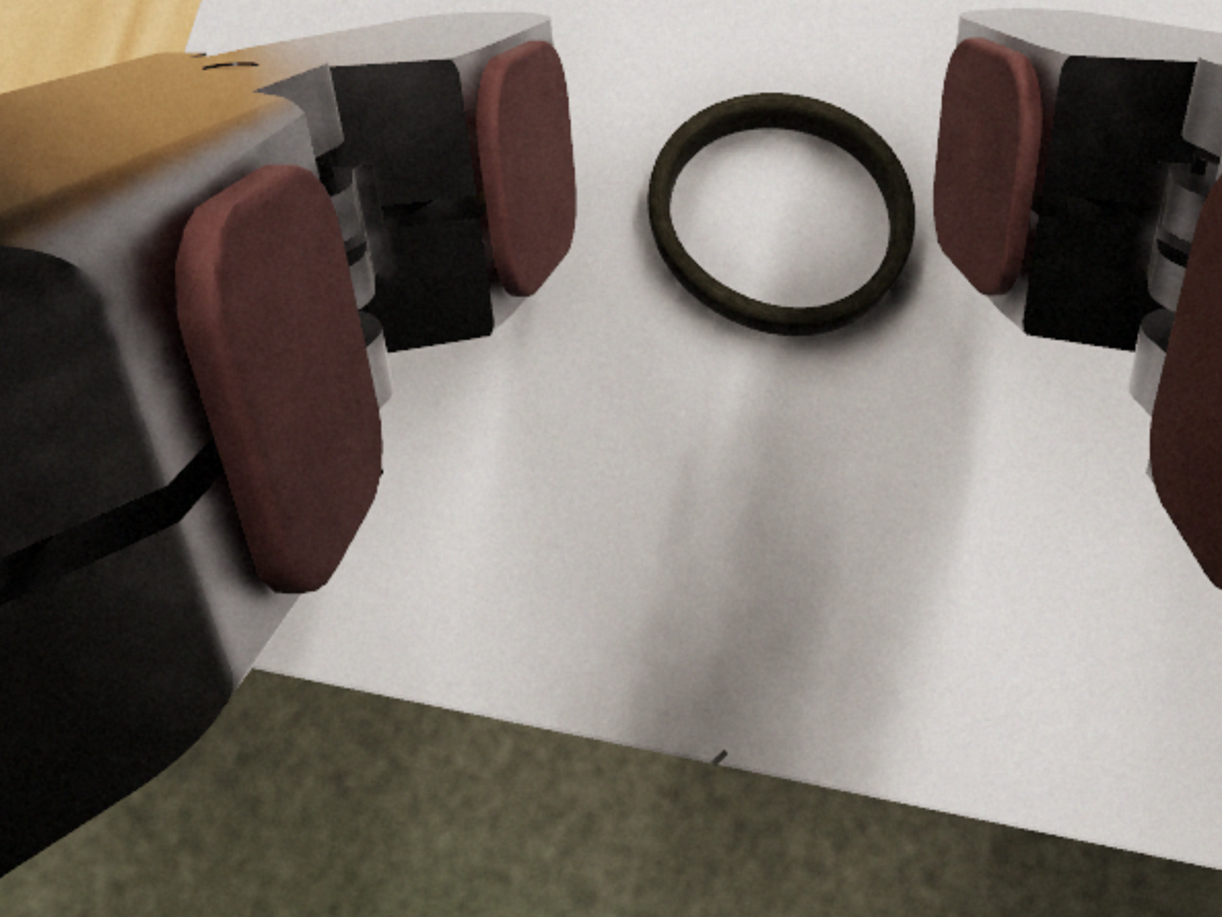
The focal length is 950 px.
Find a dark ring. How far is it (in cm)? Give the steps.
Position in the image: (701, 130)
Edges: (649, 214), (914, 214)
Size in the image = 914 - 649 = 265 px
True size ~ 4.6 cm
Distance = focal length * true size / size in the image = 950 * 4.6 / 265 = 16.5 cm
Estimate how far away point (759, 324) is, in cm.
16.4
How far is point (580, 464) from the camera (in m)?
0.166
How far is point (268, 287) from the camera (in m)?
0.064
